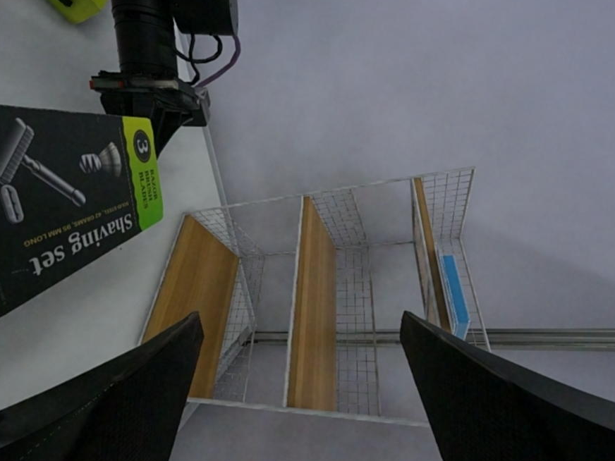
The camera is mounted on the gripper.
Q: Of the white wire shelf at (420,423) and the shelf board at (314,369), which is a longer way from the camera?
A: The shelf board
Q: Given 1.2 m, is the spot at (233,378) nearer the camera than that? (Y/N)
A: Y
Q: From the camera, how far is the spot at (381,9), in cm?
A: About 52.2 cm
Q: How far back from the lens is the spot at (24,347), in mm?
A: About 289 mm
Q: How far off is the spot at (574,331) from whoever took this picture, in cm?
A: About 56.3 cm
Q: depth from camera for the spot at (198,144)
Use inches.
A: About 23.8 in
